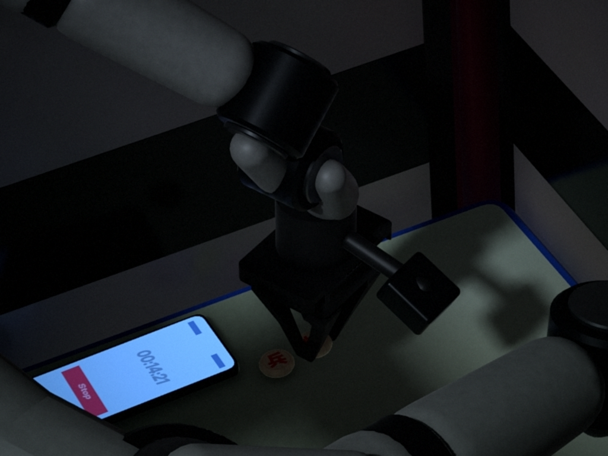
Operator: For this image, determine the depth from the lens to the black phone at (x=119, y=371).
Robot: 1.82 meters
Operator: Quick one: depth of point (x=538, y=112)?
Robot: 1.85 meters
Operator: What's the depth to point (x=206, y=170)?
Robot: 1.84 meters
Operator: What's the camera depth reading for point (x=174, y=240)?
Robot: 1.87 meters
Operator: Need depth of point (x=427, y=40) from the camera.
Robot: 1.85 meters
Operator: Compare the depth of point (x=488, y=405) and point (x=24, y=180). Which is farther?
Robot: point (x=24, y=180)
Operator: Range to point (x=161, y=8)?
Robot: 1.53 meters
